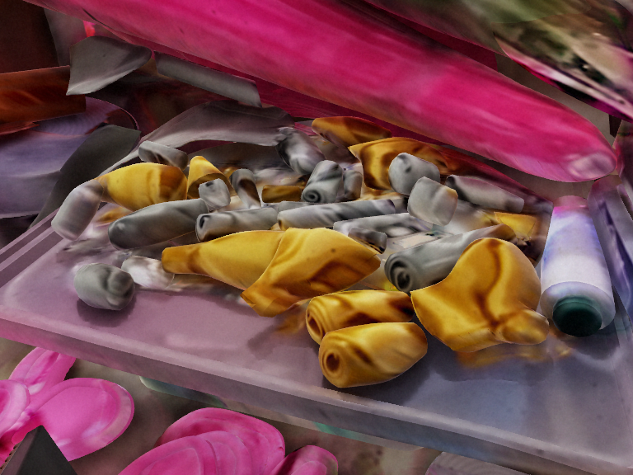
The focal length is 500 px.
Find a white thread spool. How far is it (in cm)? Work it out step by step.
Location: (565, 256)
Opposite edges: (540, 272), (605, 261)
Size in the image = sqrt((605 - 540)**2 + (272 - 261)**2) = 66 px
True size ~ 2.2 cm
Depth = focal length * true size / size in the image = 500 * 2.2 / 66 = 16.7 cm
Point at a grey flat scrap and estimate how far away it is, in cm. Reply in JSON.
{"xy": [199, 121], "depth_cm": 22.7}
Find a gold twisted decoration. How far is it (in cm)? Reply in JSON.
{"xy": [243, 257], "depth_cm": 15.4}
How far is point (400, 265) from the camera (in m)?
0.158
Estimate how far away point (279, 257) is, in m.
0.150
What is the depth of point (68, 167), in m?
0.207
